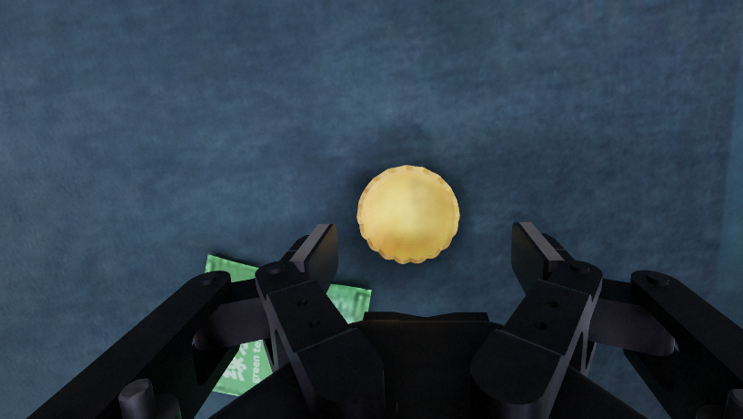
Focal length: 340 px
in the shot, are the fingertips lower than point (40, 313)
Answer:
Nope.
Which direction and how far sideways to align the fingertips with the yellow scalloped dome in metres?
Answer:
For the yellow scalloped dome: 0.007 m left.
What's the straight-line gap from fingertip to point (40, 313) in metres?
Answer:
I estimate 0.234 m.
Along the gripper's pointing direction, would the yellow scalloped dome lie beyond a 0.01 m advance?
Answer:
yep
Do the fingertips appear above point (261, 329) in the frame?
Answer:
Yep.
